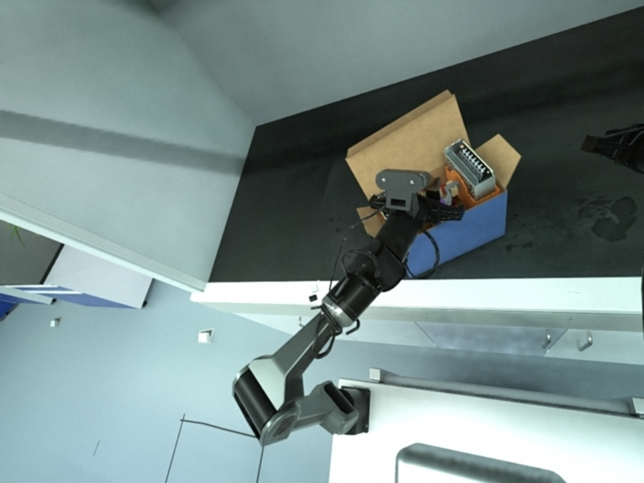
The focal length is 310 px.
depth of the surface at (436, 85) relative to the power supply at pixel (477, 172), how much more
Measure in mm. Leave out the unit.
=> 447
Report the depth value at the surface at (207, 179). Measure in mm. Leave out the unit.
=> 1112
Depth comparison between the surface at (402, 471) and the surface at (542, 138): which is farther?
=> surface at (542, 138)
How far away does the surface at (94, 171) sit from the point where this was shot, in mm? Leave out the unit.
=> 785
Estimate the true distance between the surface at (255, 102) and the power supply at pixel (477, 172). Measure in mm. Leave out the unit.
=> 1009
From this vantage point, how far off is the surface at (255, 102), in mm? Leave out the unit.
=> 1265
